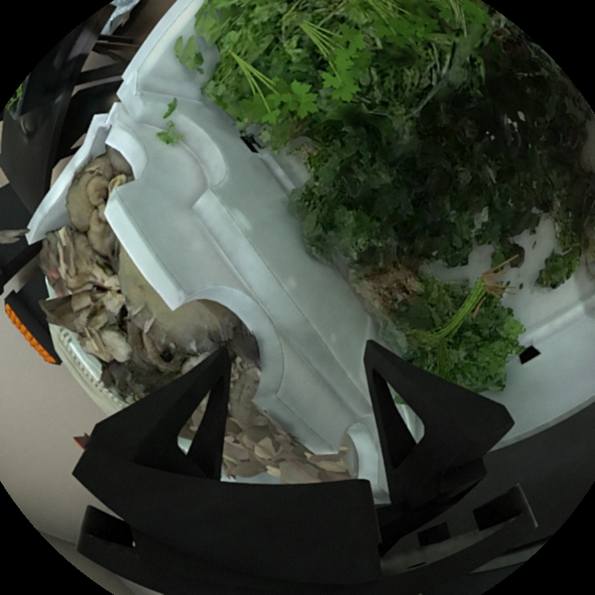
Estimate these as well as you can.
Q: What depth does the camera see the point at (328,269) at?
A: 26.7 cm.
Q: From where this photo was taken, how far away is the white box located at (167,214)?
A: 14.9 cm.
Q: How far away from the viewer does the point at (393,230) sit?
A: 23.9 cm.
